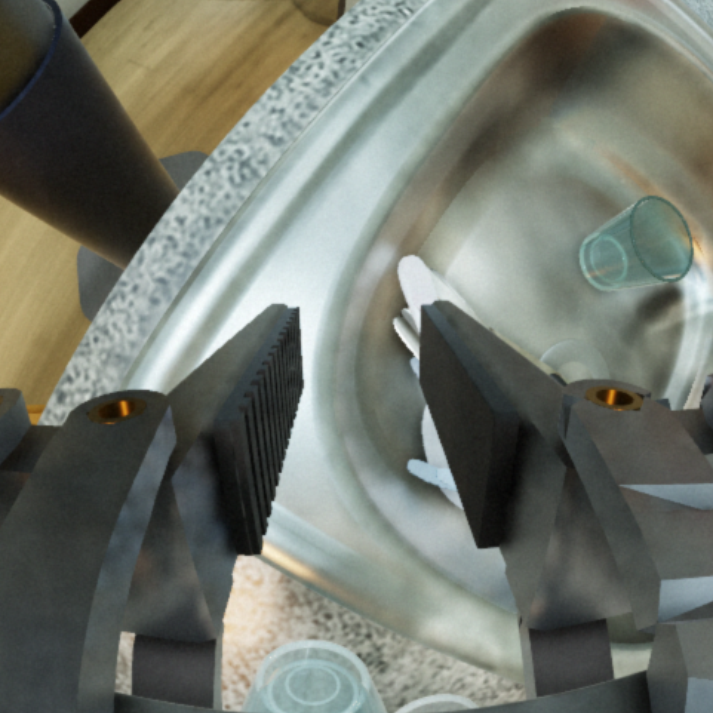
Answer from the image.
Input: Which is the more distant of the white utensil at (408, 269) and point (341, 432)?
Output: white utensil at (408, 269)
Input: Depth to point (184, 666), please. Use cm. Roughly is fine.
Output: 4
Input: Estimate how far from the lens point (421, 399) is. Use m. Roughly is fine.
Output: 0.37
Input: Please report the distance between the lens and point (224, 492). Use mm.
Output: 53
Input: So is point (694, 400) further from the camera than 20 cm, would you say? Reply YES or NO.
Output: YES
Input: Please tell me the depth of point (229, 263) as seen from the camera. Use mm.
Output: 198
